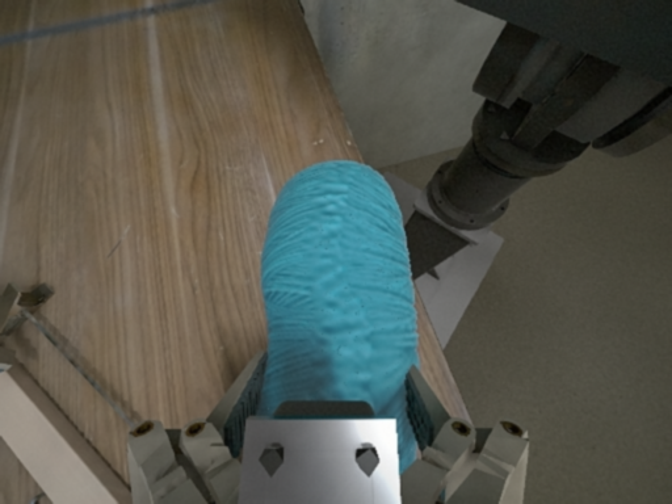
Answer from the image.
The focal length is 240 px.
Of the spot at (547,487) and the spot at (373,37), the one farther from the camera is the spot at (547,487).
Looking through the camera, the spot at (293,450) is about 1.6 inches away.
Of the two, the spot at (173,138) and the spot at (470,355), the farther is the spot at (470,355).
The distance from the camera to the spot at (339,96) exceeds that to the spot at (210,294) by 23.9 inches.
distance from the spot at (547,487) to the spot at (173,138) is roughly 59.0 inches
